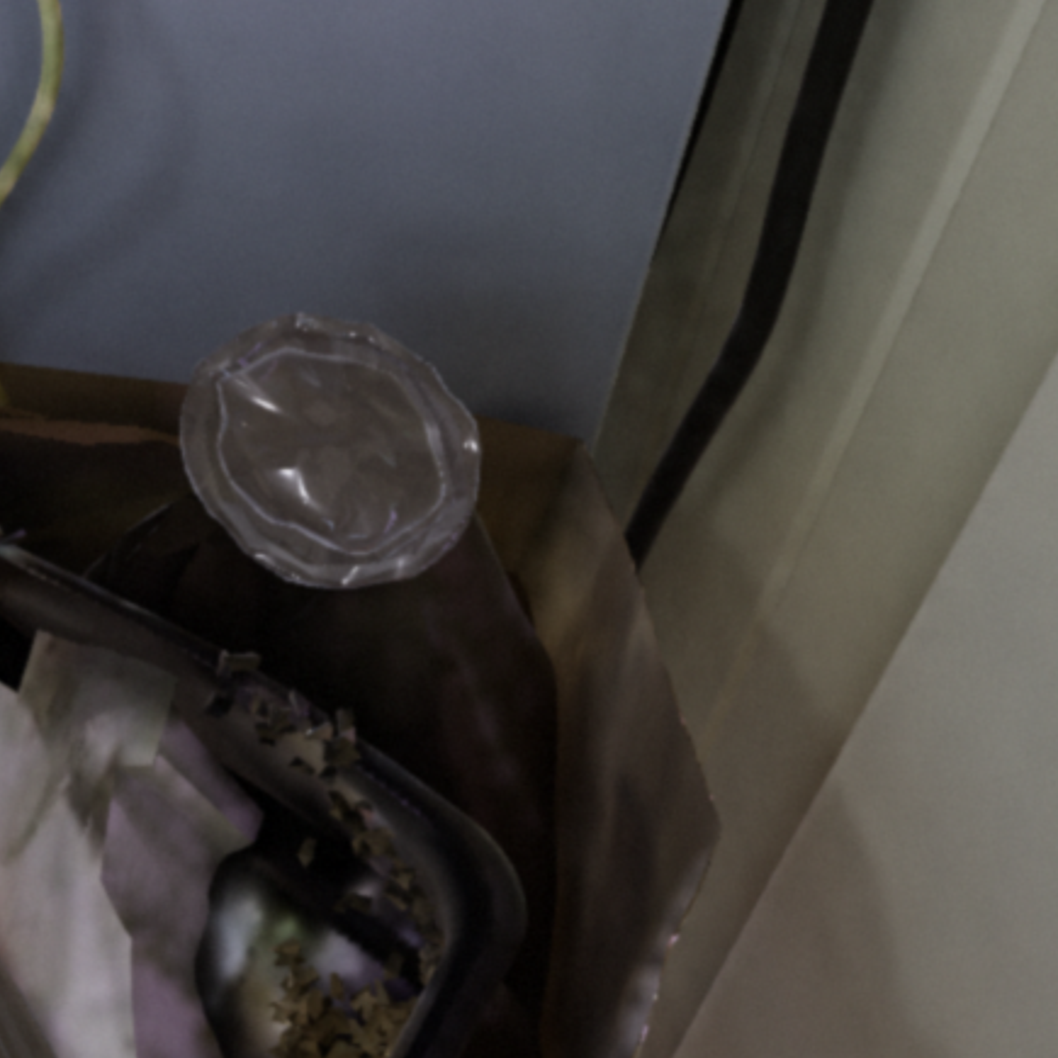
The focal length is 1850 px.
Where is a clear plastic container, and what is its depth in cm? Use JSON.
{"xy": [341, 497], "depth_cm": 29.7}
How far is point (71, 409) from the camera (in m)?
0.402
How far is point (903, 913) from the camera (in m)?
0.375
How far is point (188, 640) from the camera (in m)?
0.296
